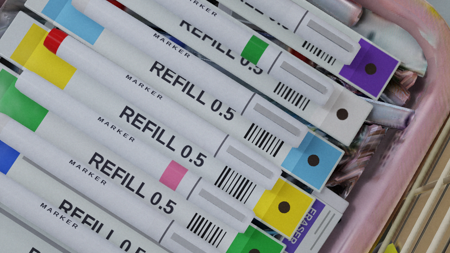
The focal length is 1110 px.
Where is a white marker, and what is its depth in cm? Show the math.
Position in the image: (161, 166)
Edges: (18, 77), (179, 179)
Span in pixels = √((179 - 18)² + (179 - 77)²) = 191 px
Real span ≈ 9.8 cm
Distance = focal length × real span / span in pixels = 1110 × 9.8 / 191 = 57.0 cm
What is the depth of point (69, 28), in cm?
58.4
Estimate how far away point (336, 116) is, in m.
0.585
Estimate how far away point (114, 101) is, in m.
0.580
